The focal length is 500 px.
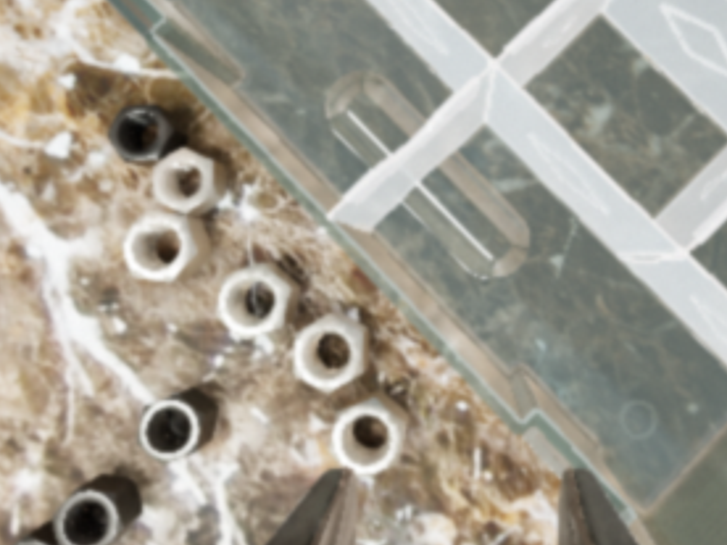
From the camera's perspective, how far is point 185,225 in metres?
0.196

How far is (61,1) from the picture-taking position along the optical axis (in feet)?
0.716

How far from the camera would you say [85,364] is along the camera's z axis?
0.218 meters

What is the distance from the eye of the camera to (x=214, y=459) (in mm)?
208

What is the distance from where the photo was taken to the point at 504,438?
18.4 cm

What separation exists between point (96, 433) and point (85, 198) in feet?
0.279

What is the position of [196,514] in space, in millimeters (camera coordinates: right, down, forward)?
(-50, 81, 210)

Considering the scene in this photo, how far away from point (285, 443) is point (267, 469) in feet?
0.036

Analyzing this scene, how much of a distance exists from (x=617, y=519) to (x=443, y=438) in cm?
11.6

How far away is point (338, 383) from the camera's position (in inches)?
7.28

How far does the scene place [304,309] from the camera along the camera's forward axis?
0.200 metres

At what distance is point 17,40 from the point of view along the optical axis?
22.2 cm

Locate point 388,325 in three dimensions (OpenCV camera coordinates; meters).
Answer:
(0.016, 0.017, 0.193)

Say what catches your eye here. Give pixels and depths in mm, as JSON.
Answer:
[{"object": "dark nut", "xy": [80, 522], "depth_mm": 211}, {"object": "silver nut", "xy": [346, 327], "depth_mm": 184}]

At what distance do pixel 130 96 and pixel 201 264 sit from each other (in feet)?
0.235
